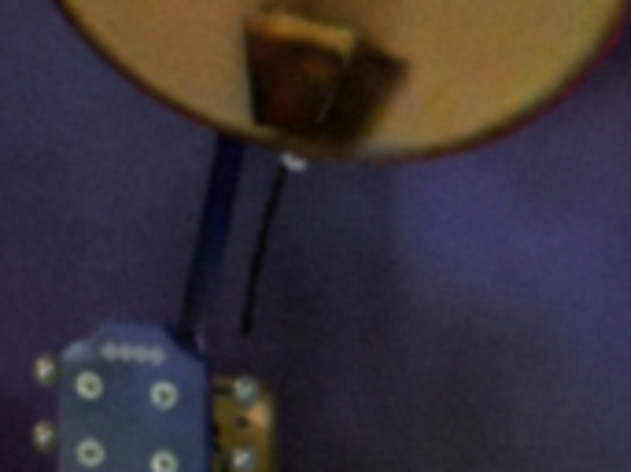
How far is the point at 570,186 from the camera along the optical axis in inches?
87.79

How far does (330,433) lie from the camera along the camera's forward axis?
7.639 ft

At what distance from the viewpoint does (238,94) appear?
84.36 inches

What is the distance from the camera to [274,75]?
212.2 centimetres

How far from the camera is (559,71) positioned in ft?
6.853

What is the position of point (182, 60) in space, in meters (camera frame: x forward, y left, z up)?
(2.145, 0.065, 0.085)

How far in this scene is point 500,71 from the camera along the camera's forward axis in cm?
209.7

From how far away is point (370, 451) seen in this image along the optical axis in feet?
7.631

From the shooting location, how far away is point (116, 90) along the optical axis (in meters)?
2.280

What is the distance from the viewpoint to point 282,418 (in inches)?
91.85
